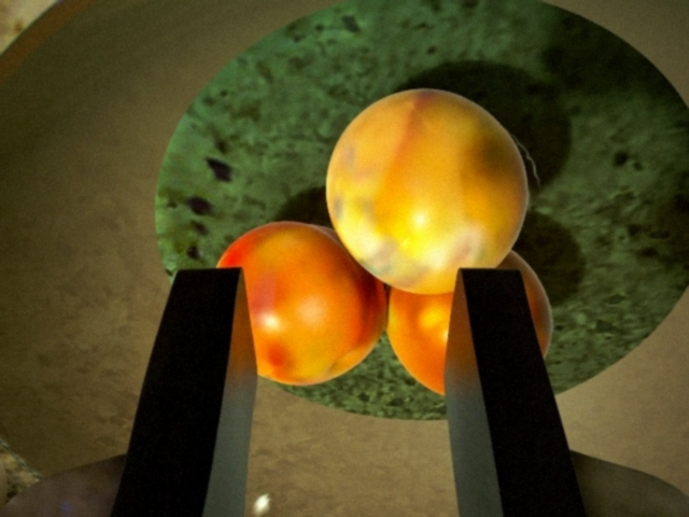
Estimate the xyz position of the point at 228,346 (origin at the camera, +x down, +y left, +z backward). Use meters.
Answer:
(0.009, 0.012, -0.070)

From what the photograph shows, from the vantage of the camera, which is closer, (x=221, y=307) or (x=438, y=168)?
(x=221, y=307)

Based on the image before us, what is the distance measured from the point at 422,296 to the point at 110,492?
181mm

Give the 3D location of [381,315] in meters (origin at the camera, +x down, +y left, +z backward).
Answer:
(0.021, -0.014, -0.245)

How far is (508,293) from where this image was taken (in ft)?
0.25

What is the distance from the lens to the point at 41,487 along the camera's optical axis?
2.37 inches

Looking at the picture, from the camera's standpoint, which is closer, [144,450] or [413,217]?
[144,450]

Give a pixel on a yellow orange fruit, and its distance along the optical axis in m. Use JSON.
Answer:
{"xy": [419, 195], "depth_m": 0.187}

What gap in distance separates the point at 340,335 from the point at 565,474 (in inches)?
6.78

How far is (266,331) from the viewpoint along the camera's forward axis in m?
0.22

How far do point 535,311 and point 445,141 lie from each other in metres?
0.08

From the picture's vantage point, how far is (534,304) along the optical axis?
0.23 meters

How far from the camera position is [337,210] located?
8.25 inches

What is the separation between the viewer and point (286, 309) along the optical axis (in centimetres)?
22.2

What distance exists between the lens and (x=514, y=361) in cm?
6.8

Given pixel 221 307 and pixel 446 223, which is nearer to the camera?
pixel 221 307

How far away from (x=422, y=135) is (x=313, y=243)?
0.201 feet

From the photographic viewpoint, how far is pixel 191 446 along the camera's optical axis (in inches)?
2.38
